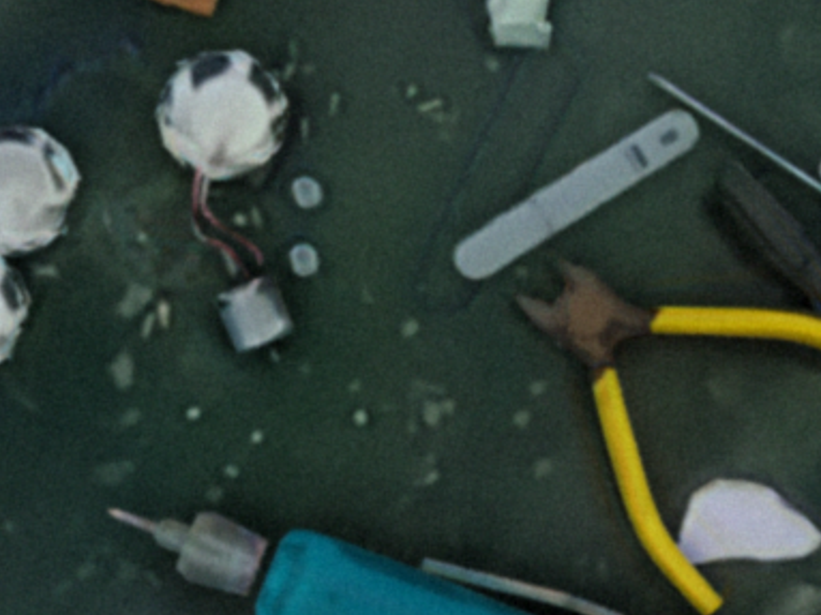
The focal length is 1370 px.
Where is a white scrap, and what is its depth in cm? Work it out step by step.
Position in the image: (732, 530)
Endpoints: (683, 521), (810, 521)
Apparent span = 810 - 683 = 127 px
Physical span ≈ 4.2 cm
Distance = focal length * physical span / apparent span = 1370 * 4.2 / 127 = 45.3 cm
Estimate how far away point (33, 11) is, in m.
0.475
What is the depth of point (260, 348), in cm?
45.9
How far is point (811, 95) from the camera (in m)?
0.475
